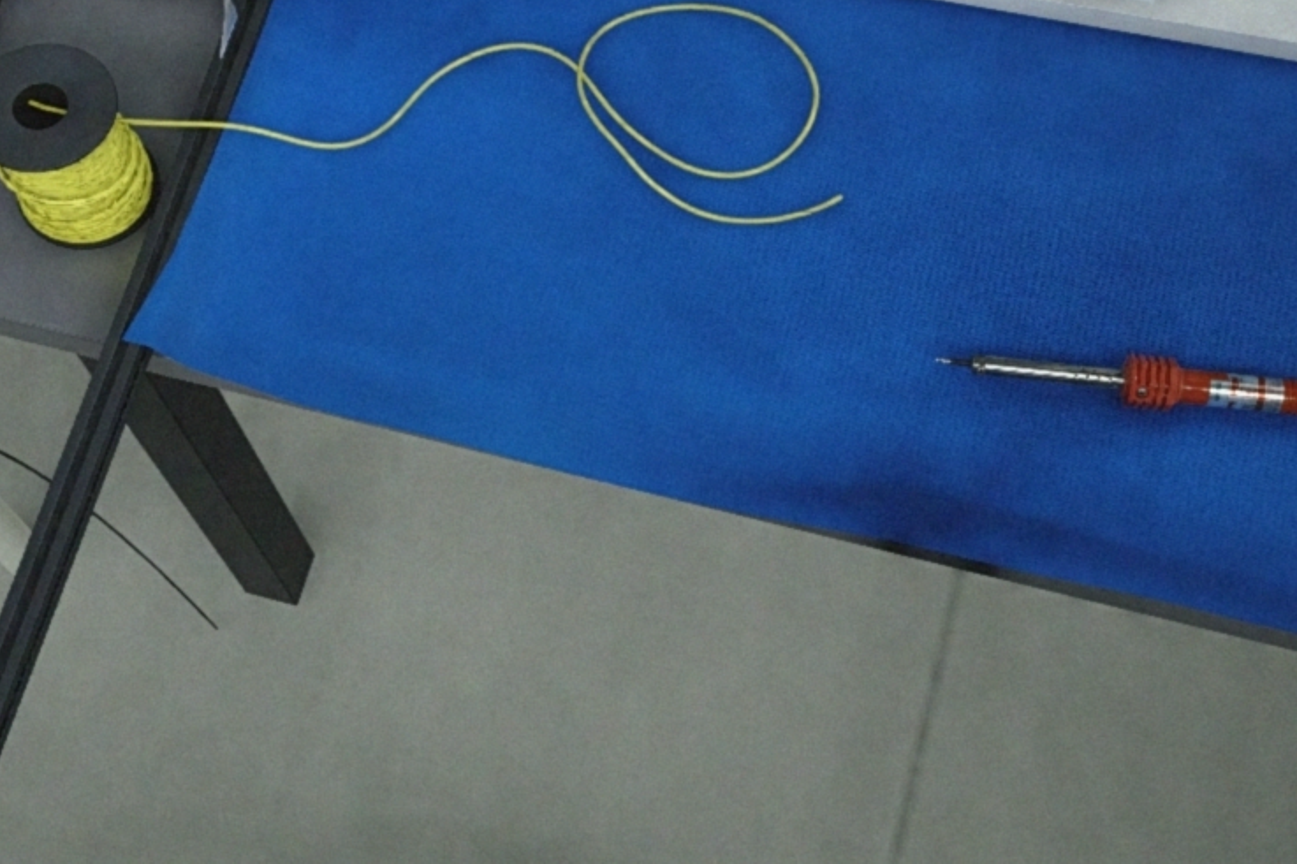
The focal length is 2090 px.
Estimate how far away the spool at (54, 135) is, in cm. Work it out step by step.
True size ≈ 11.8 cm
Opposite edges: (11, 51), (111, 244)
Size in the image = √((111 − 11)² + (244 − 51)²) = 217 px
Distance = focal length × true size / size in the image = 2090 × 11.8 / 217 = 113.6 cm
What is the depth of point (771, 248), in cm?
108.6
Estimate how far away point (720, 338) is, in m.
1.07
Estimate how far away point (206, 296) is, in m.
1.11
